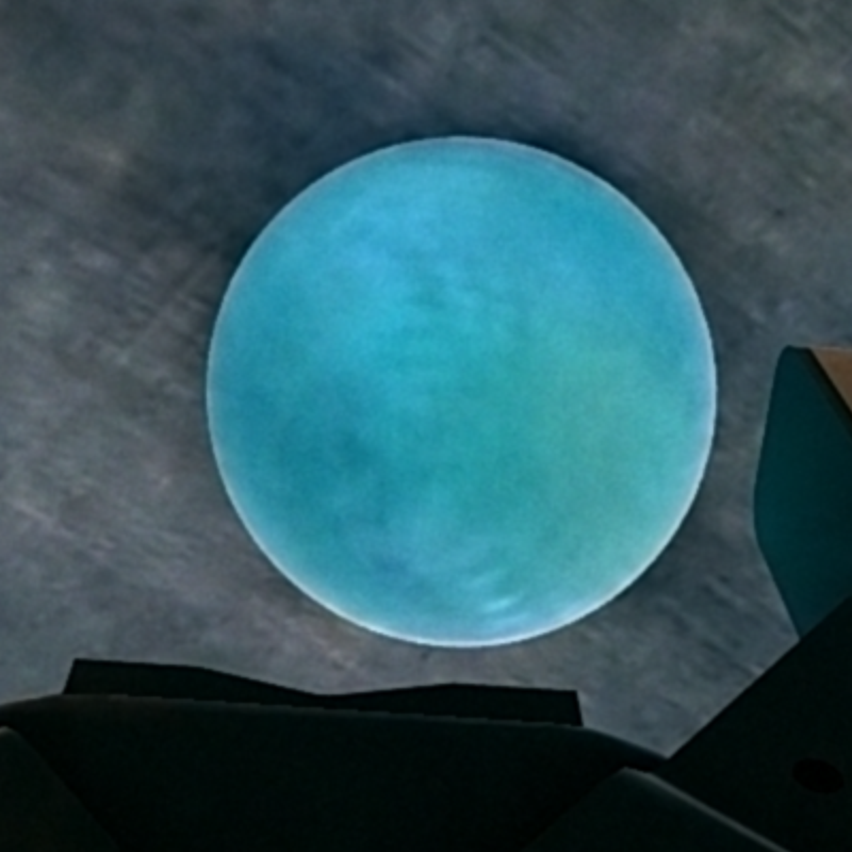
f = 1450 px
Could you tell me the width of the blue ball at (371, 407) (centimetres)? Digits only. 6
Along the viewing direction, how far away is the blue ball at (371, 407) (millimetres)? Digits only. 149
